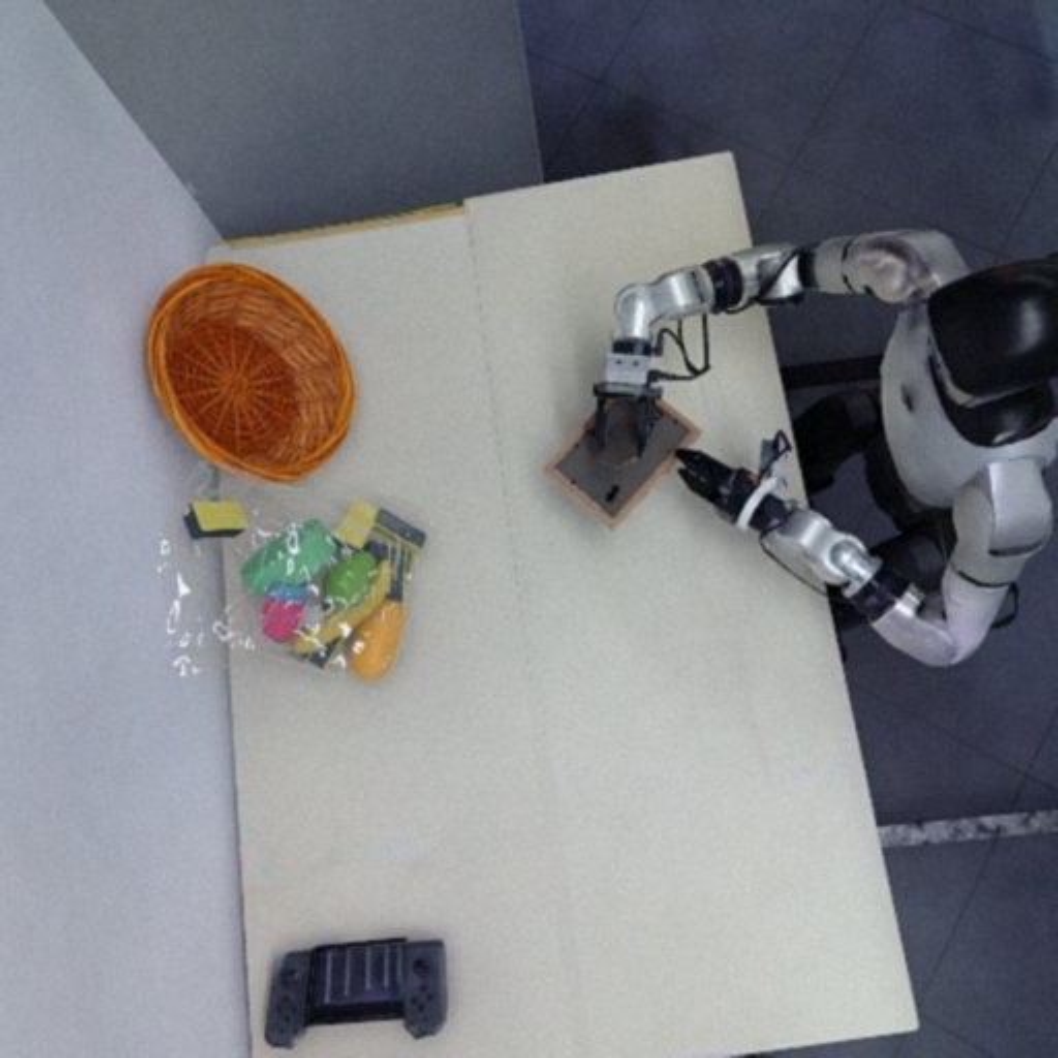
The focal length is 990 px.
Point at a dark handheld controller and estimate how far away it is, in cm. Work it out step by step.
Location: (350, 968)
Endpoints: (268, 999), (446, 984)
Size in pixels = sqrt((446 - 268)**2 + (999 - 984)**2) = 179 px
Physical size ~ 22.2 cm
Distance = focal length * physical size / size in pixels = 990 * 22.2 / 179 = 122.8 cm
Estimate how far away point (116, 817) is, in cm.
101.7
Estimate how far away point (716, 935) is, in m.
1.23
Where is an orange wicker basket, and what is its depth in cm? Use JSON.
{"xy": [288, 408], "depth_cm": 141.0}
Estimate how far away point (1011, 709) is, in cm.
198.6
